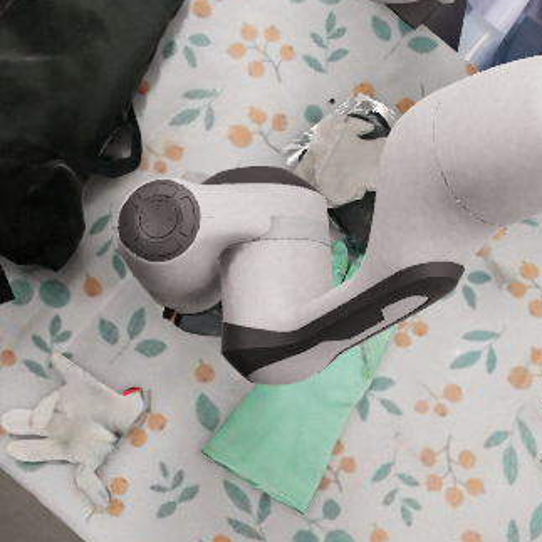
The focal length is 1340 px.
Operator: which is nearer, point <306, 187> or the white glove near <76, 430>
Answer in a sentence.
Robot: Point <306, 187> is closer.
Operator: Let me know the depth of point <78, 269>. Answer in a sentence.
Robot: It's about 1.54 m away.
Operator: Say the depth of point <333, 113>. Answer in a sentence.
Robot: The depth is 1.54 m.
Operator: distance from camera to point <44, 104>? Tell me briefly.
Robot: Maybe 1.53 m.
